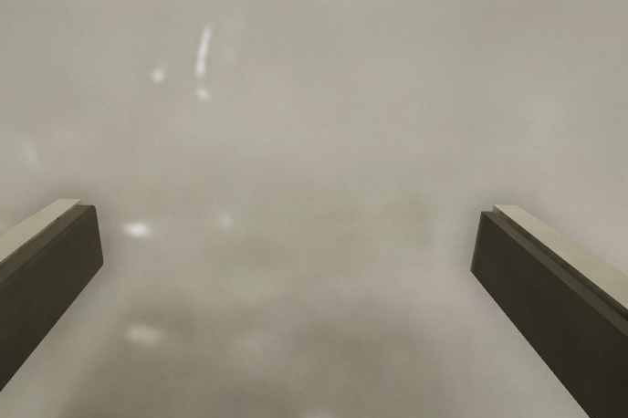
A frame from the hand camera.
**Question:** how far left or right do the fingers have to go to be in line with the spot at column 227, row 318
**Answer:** Left 1.3 centimetres.

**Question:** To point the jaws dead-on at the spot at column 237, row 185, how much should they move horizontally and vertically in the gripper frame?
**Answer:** Left 1.1 centimetres and up 0.2 centimetres.

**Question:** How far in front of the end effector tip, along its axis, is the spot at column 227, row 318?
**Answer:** 1.1 centimetres.

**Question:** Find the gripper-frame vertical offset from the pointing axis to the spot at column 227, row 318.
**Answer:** Down 2.5 centimetres.

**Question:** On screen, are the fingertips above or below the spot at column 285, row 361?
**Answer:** Above.

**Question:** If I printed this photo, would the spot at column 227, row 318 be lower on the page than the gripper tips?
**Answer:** Yes.

